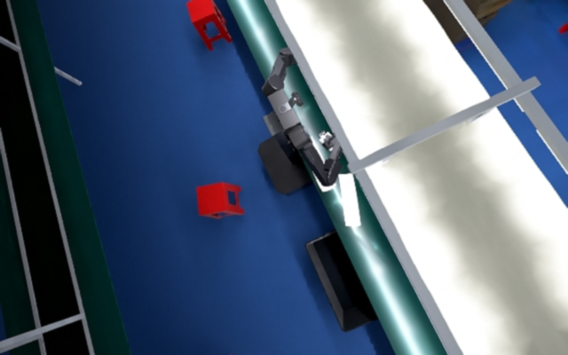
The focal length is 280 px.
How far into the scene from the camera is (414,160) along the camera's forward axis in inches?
51.16

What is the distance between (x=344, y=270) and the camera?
2784 mm

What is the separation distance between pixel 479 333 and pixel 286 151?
5.454ft

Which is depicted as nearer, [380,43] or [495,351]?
[495,351]

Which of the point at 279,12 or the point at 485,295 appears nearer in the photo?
the point at 485,295

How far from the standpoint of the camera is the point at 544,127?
1.100m

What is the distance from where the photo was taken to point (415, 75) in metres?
1.365

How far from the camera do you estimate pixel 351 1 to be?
1.494m

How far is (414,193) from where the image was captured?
127.5 centimetres

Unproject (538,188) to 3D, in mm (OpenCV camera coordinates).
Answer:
(1078, 47, 1190)

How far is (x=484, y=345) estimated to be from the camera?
3.711 ft

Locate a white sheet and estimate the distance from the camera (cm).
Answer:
[346,194], 217.2 cm

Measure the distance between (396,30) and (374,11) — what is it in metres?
0.163

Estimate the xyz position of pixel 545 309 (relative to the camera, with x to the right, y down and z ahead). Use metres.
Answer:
(1.039, 0.524, 1.115)

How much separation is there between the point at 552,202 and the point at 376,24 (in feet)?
3.725

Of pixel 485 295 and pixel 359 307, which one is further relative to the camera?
pixel 359 307

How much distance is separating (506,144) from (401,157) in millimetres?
443

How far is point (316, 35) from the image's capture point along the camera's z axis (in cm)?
149.6
